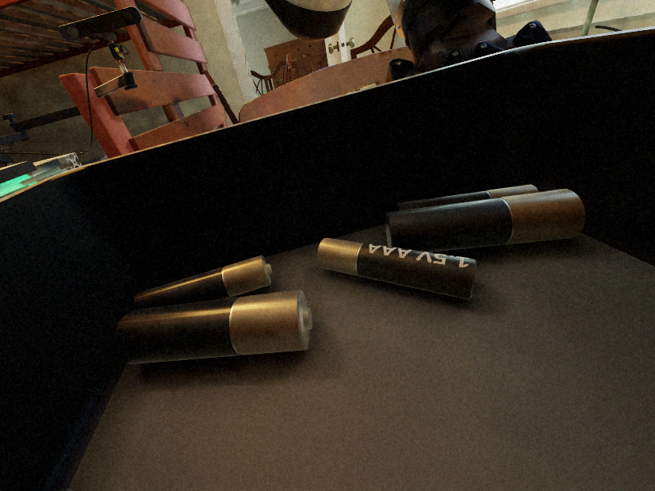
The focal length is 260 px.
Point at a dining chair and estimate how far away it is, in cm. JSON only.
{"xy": [370, 42], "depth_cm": 122.4}
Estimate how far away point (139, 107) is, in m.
0.912
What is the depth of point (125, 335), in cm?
6.4
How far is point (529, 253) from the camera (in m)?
0.073
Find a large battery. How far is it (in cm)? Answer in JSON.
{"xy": [170, 324], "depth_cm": 6.3}
